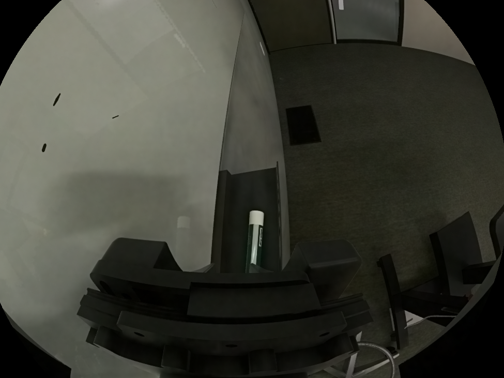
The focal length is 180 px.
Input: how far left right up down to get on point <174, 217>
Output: left: 5.1 centimeters, up: 3.9 centimeters
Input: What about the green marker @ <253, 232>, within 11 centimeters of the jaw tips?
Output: yes
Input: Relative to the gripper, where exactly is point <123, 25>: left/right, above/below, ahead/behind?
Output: left: 9.5 centimeters, up: 22.2 centimeters, forward: 4.5 centimeters
